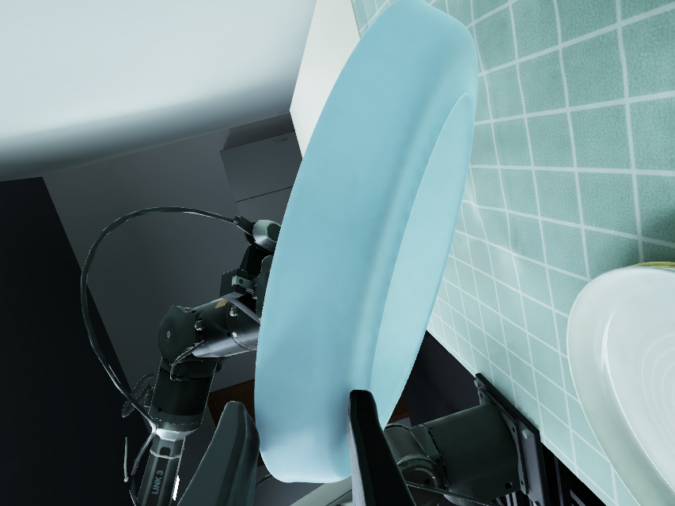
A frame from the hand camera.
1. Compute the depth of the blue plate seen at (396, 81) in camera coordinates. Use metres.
0.110 m.
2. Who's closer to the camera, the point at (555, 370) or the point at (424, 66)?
The point at (424, 66).
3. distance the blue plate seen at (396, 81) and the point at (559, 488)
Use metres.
0.548 m.
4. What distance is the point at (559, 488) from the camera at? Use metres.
0.508 m.
